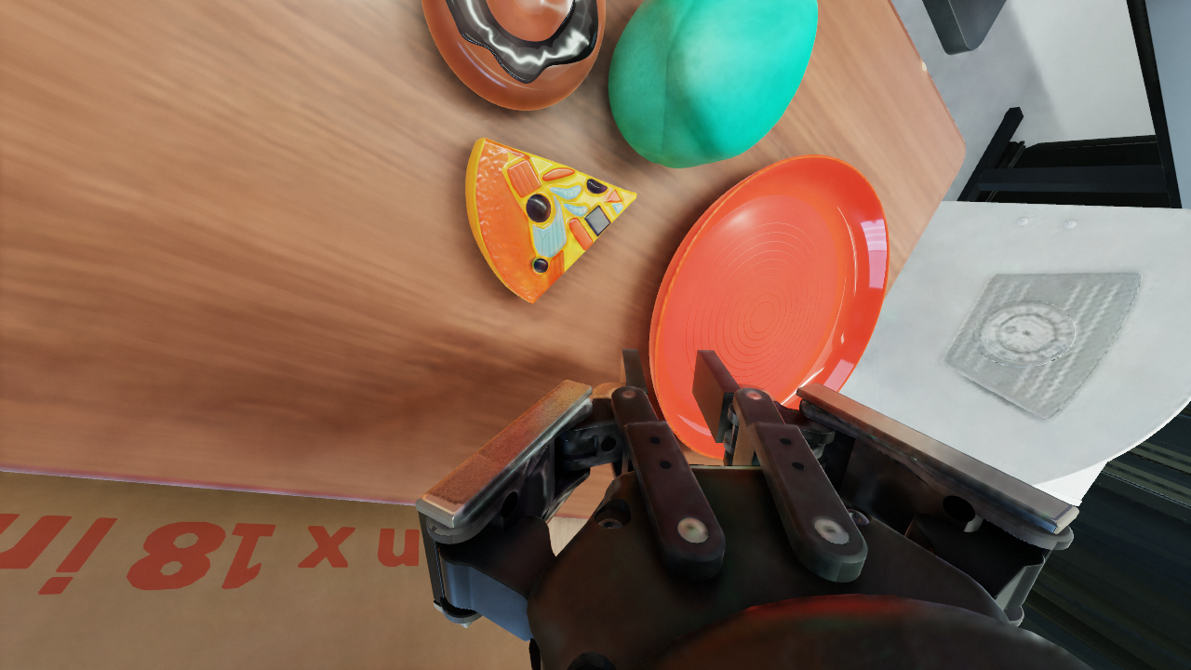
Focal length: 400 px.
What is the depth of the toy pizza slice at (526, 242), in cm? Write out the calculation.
Actual size ~ 5.2 cm
Edge pixels: (509, 289), (558, 162)
Apparent size = sqrt((558 - 509)**2 + (289 - 162)**2) = 136 px
Distance = focal length * actual size / apparent size = 400 * 5.2 / 136 = 15.3 cm
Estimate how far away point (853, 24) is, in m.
0.211
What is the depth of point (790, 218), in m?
0.234
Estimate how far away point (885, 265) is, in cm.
25.7
